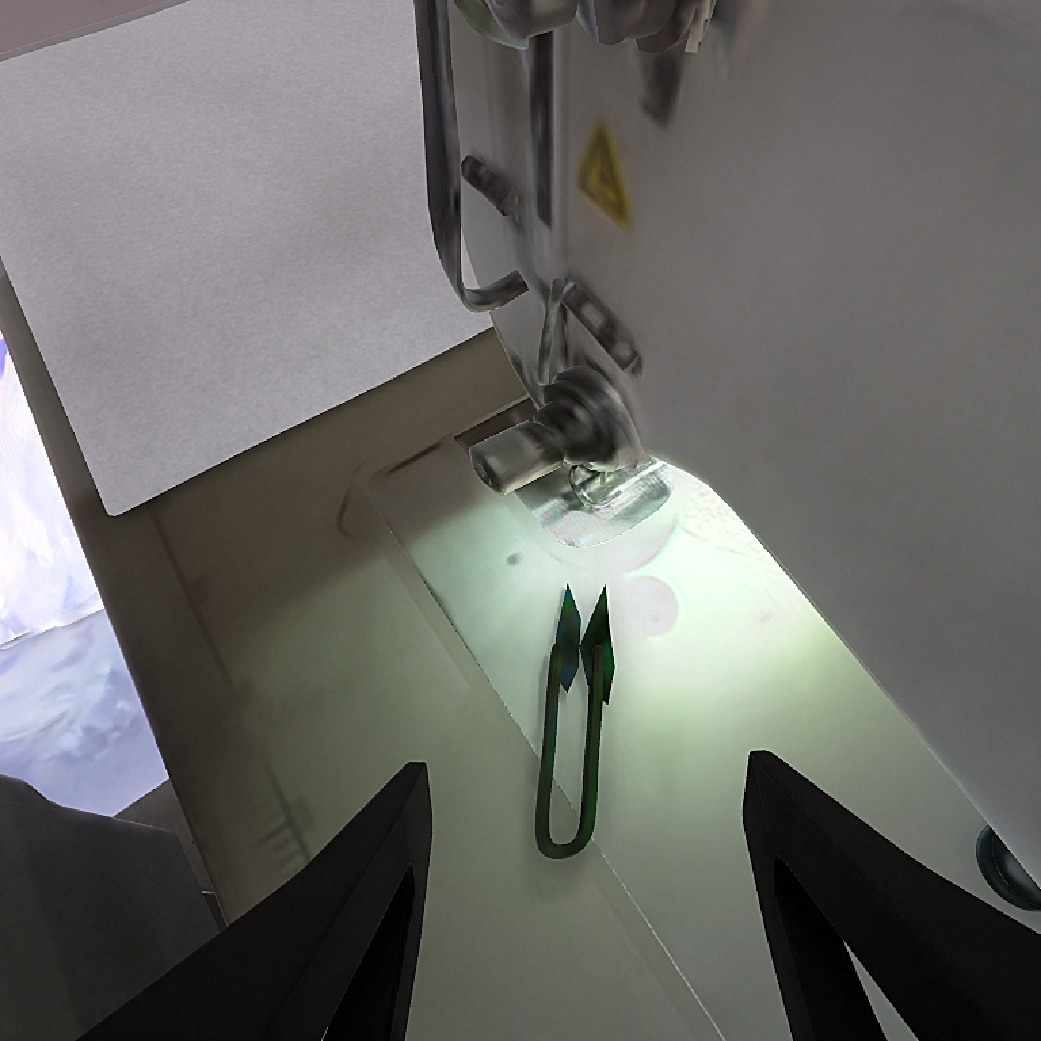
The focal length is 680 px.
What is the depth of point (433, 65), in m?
0.107
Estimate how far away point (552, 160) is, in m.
0.130
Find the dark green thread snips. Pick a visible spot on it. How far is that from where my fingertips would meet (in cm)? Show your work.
Where the fingertips would meet: pixel (584, 787), depth ≈ 10.8 cm
Dark green thread snips: pixel (595, 637), depth ≈ 25.6 cm
Ahead = object depth - fingertip depth = 25.6 - 10.8 = 14.8 cm
Right of the fingertips ≈ 1.8 cm
Down from the fingertips ≈ 0.2 cm
Total distance = √(ahead² + right² + down²) = √(14.8² + 1.8² + 0.2²) = 14.9 cm
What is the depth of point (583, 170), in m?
0.123
